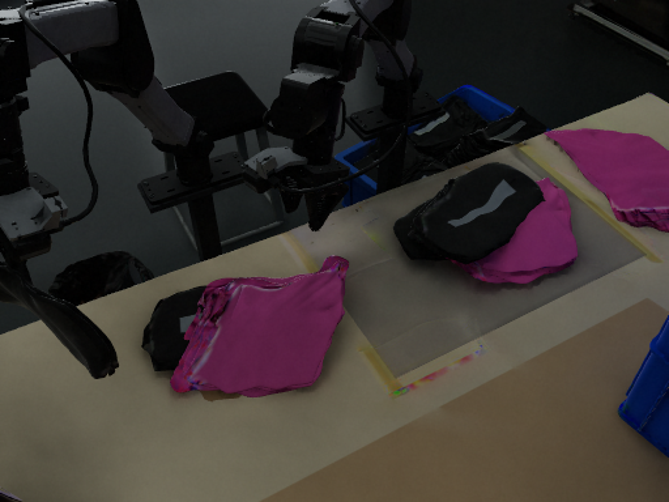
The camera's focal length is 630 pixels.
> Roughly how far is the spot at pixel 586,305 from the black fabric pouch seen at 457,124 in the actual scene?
Taking depth into account, the spot at pixel 586,305 and the black fabric pouch seen at 457,124 are 115.5 centimetres apart.
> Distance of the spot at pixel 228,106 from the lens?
Along the camera's viewing axis, the spot at pixel 228,106 is 191.2 centimetres out.
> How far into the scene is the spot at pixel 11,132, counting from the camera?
The estimated depth of the spot at pixel 11,132 from the camera is 66.6 centimetres.
